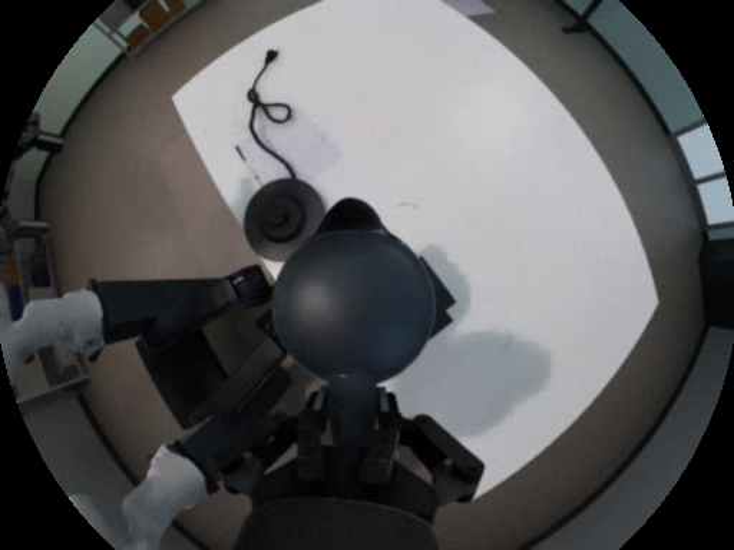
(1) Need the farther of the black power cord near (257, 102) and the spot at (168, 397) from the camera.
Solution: The spot at (168, 397).
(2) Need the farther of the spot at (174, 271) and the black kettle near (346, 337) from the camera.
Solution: The spot at (174, 271).
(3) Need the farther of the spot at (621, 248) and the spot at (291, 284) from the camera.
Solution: The spot at (621, 248).
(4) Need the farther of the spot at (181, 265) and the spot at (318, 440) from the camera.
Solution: The spot at (181, 265).
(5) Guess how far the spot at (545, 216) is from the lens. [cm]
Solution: 41.8 cm from the camera.
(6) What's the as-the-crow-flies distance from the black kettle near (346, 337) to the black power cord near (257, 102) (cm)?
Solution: Looks like 51.0 cm.
